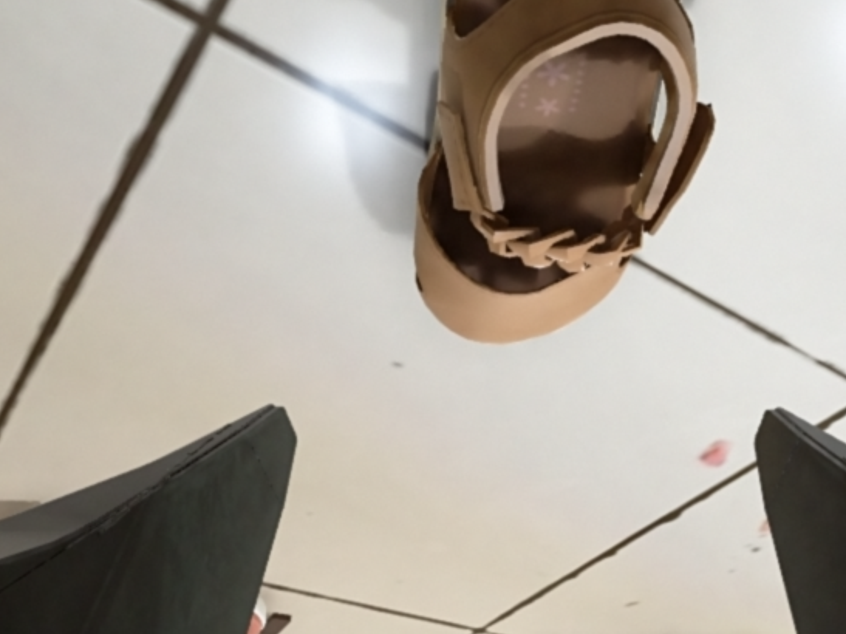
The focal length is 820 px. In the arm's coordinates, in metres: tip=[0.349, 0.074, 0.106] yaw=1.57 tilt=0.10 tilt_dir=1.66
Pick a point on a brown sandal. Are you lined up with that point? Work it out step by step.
Brown sandal: pixel (531, 129)
Going straight down, the gripper lands at: (503, 197)
Offset right in the picture ≈ 0.010 m
Offset up in the picture ≈ -0.016 m (measured in the arm's xy plane; from this camera angle, the point appears above the landing spot)
Picture right, in the arm's axes = (cos(yaw), sin(yaw)) = (cos(1.57), sin(1.57)) = (0.001, 1.000)
Picture up, in the arm's axes = (-sin(yaw), cos(yaw)) = (-1.000, 0.001)
Move = offset right * picture right + offset up * picture up = 0.010 * (0.001, 1.000) + (-0.016) * (-1.000, 0.001) = (0.016, 0.010) m
Goal = tip + move = (0.349, 0.074) + (0.016, 0.010) = (0.365, 0.084) m
Length of the move = sqrt(0.016^2 + 0.010^2) = 0.019 m
Lined up (within 0.02 m)? 0.019 < 0.02, so yes
